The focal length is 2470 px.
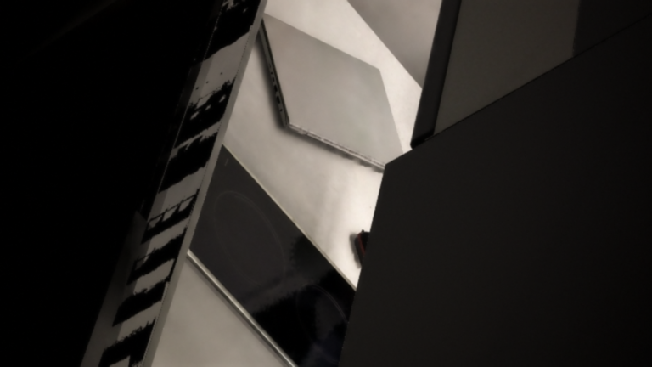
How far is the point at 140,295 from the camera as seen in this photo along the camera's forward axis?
138.70 inches

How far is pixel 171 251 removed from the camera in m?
3.568

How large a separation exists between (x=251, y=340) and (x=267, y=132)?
18.51 inches

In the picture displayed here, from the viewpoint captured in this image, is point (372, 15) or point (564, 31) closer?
point (564, 31)

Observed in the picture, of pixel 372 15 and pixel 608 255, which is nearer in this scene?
pixel 608 255

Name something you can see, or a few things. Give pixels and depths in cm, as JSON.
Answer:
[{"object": "grey rectangular slab", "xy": [356, 93], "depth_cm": 441.5}]

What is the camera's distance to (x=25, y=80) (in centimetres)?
468.9

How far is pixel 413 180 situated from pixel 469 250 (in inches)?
10.51

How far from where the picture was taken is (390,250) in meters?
3.080

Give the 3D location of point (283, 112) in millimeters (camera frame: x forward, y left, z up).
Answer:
(4177, 72, 120)

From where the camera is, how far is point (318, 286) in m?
4.022

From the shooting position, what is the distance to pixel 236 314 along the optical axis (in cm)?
379.1

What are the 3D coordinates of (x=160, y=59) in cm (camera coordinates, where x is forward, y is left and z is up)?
(426.9, 28.6, 21.5)

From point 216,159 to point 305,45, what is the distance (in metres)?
0.640

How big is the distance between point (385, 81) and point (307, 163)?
0.440 metres

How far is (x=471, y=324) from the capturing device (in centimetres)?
280.0

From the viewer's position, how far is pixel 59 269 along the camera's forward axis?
4027 millimetres

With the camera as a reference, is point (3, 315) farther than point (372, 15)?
No
